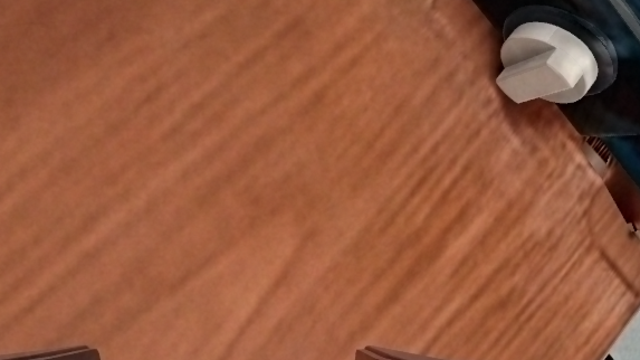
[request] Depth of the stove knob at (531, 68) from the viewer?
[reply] About 18.2 cm
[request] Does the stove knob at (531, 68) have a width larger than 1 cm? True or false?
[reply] True
